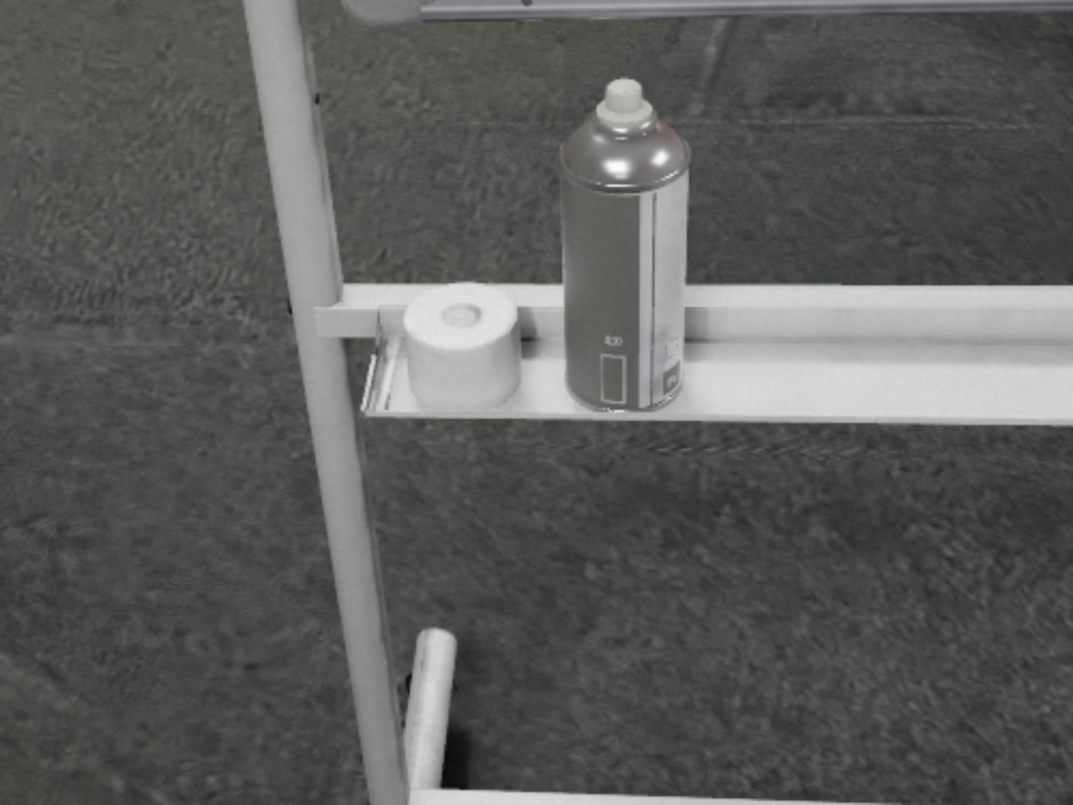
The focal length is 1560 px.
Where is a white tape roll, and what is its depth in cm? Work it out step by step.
Location: (453, 359)
Opposite edges: (462, 283), (462, 410)
Size in pixels = 410 - 283 = 127 px
Actual size: about 7.3 cm
Distance = focal length * actual size / size in pixels = 1560 * 7.3 / 127 = 89.7 cm
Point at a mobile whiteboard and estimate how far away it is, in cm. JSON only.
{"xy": [930, 338], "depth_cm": 87.8}
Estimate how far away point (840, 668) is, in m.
1.545
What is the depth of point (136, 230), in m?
2.266
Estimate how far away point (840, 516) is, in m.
1.717
